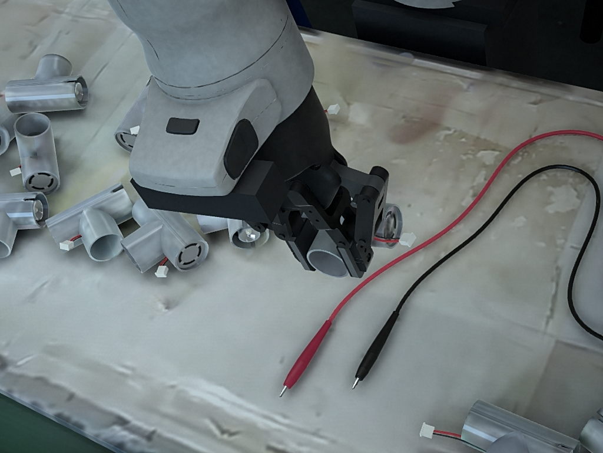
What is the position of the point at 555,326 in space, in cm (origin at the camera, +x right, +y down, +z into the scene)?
(18.9, 7.4, 77.3)

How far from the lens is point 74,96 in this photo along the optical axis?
993 millimetres

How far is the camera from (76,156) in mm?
980

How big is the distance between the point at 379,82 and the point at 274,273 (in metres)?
0.223

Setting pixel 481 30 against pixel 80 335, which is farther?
pixel 481 30

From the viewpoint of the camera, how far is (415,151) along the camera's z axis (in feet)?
2.957

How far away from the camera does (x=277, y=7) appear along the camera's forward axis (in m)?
0.577

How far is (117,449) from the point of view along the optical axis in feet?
2.575

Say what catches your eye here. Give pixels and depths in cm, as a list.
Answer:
- grey housing [29, 145]: 93.5 cm

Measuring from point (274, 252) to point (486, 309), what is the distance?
18.5 cm

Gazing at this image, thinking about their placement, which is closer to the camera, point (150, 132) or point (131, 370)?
point (150, 132)

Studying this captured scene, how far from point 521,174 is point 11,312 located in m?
0.445

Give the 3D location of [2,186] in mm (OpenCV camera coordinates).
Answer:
(-281, -37, 976)

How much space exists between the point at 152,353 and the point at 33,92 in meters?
0.319

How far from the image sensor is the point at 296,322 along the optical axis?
820 millimetres

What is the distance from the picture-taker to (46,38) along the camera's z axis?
3.591 feet

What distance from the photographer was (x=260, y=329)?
0.823 metres

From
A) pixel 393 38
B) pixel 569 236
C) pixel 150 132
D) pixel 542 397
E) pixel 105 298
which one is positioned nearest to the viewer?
pixel 150 132
